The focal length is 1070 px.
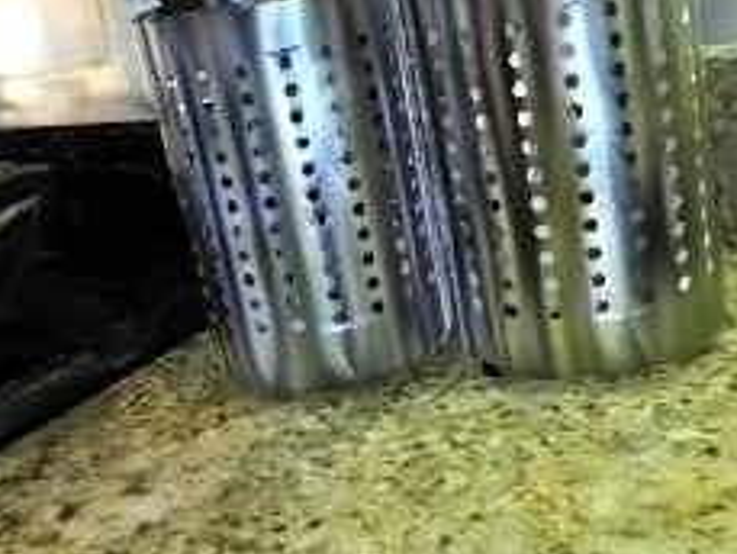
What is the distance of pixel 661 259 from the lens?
447mm

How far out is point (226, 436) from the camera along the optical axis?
0.47m

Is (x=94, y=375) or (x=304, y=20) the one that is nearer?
(x=304, y=20)

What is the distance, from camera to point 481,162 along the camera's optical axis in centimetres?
44.1

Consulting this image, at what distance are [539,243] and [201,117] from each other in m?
0.15

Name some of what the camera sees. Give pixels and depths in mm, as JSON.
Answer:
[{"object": "steel utensil holder", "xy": [217, 37], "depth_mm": 437}]

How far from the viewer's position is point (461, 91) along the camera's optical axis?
1.422 feet

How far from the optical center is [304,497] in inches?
16.34

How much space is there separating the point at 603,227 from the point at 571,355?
0.187ft

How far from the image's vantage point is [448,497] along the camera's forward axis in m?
0.40

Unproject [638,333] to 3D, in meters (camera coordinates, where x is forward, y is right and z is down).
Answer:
(0.453, 0.108, 0.023)

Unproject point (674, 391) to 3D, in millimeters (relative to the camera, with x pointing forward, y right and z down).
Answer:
(446, 120, 45)

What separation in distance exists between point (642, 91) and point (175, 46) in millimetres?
189

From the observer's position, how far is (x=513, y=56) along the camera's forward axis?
0.43 m

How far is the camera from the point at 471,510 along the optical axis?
0.39m

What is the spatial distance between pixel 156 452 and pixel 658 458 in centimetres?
21.0

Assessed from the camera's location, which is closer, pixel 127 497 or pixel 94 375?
pixel 127 497
